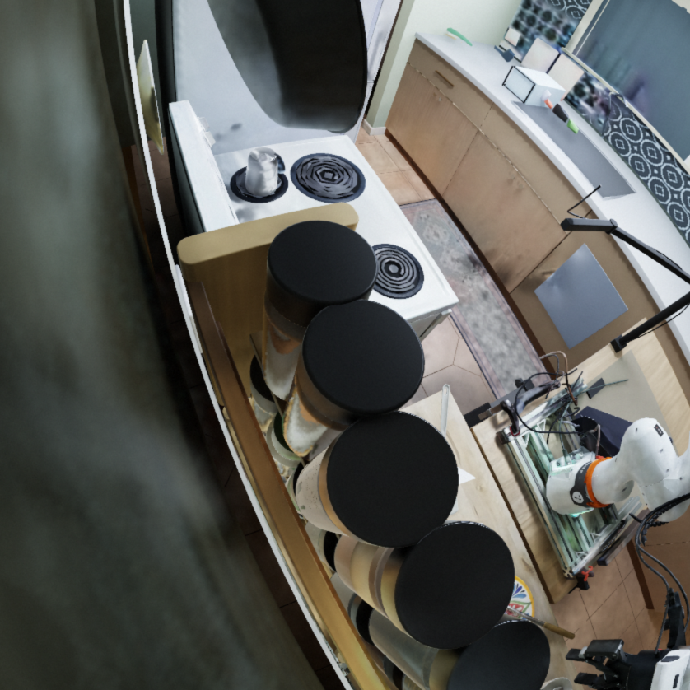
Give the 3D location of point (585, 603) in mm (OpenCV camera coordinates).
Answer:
(1424, 1527, 1620)

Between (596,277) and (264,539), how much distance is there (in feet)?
6.578

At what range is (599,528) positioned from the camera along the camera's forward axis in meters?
0.941

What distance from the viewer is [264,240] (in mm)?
170

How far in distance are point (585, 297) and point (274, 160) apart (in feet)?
5.476

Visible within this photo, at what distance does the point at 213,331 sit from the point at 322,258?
5.7 cm

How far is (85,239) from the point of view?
413 millimetres

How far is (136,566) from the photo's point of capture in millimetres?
232

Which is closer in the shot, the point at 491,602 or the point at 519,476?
the point at 491,602

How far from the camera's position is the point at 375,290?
3.408 feet

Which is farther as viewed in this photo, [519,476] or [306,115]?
[519,476]

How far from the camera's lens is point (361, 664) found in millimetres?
118

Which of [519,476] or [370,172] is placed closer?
[519,476]

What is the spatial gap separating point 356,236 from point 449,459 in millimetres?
97

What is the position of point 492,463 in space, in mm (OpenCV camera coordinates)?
(403, 324, 973)

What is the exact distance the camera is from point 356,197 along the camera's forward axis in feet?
3.850

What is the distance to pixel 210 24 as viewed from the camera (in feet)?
2.468

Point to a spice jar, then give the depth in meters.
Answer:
[339,343], 0.135 meters
